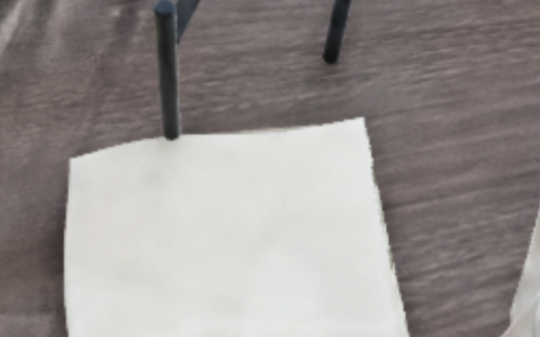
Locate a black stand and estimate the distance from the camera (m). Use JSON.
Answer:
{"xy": [165, 13], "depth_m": 0.352}

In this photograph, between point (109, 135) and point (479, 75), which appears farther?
point (479, 75)

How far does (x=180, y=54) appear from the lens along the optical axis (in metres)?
0.482

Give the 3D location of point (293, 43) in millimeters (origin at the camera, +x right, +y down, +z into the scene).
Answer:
(11, -58, 490)

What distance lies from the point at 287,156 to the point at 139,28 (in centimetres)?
10.4

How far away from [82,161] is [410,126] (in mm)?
151

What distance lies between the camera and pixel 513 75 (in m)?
0.492

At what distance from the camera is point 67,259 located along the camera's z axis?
408 mm

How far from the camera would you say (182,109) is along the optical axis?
468 millimetres

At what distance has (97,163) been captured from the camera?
1.361 ft

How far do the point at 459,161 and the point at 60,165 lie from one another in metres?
0.175

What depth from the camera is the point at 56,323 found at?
0.415m

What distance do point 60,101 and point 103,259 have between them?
3.54 inches

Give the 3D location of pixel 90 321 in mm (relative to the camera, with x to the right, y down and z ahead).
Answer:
(-70, 59, 404)

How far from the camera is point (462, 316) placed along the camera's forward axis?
432 millimetres

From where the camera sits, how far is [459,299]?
0.435m
